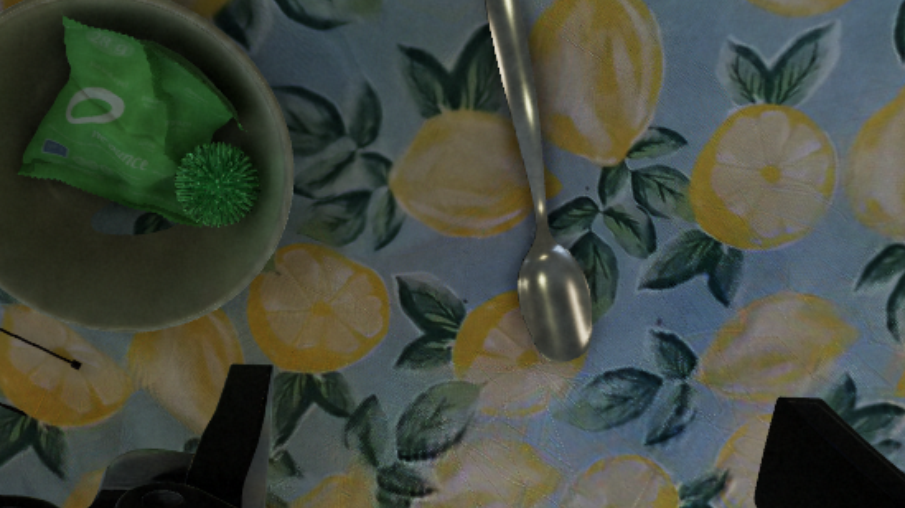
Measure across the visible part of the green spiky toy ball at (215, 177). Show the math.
True span ≈ 3.6 cm
Edge pixels: (207, 143), (227, 222)
Span in the image = √((227 − 207)² + (222 − 143)²) = 81 px
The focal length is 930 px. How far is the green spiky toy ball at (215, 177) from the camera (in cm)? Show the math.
Depth = focal length × true span ÷ span in the image = 930 × 3.6 ÷ 81 = 41.3 cm
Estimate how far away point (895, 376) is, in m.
0.528
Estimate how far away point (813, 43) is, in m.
0.450
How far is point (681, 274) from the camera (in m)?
0.494
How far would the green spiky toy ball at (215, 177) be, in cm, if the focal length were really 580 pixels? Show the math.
Depth = focal length × true span ÷ span in the image = 580 × 3.6 ÷ 81 = 25.8 cm
